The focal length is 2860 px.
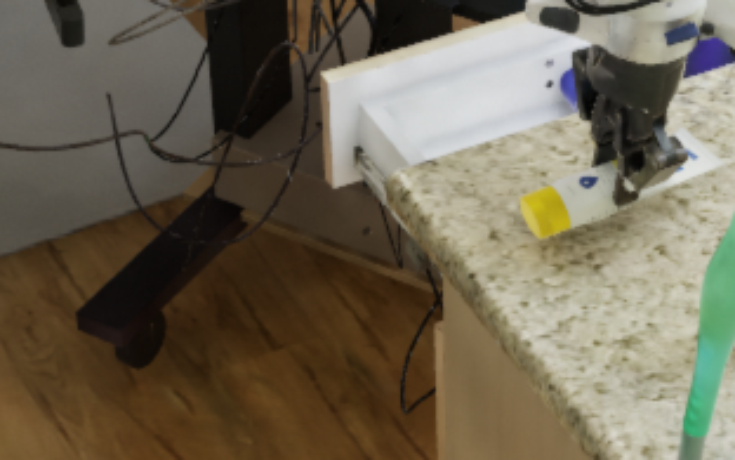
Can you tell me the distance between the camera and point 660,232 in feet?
7.50

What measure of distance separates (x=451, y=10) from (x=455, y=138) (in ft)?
0.61

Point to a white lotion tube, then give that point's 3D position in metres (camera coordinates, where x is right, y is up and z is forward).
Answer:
[583,196], at (0.170, 0.026, 2.254)

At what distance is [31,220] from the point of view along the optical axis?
143.43 inches

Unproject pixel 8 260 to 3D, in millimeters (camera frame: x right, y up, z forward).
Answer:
(-449, -38, 3595)

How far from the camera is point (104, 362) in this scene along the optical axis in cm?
344.0

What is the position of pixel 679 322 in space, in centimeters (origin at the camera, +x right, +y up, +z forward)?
(24.1, -7.1, 220.0)

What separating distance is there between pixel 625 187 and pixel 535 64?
0.37m

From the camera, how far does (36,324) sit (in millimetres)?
3498

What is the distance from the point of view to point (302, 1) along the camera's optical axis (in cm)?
402.4

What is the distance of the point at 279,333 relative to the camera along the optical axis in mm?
3471

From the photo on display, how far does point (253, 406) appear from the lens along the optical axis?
3370 millimetres

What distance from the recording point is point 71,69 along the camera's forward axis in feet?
12.79
